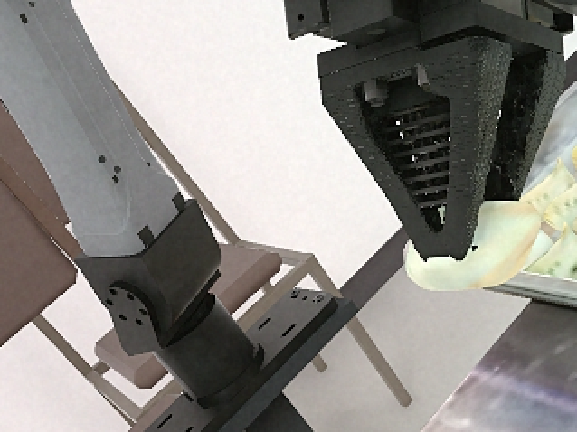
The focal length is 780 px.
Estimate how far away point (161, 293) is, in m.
0.50
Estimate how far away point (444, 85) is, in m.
0.25
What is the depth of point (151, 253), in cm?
49.5
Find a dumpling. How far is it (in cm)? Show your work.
Location: (489, 266)
Edge pixels: (418, 283), (540, 217)
Apparent span = sqrt((540 - 418)^2 + (283 - 217)^2) = 139 px
True span ≈ 5.0 cm
Distance = focal length * true span / apparent span = 780 * 5.0 / 139 = 28.1 cm
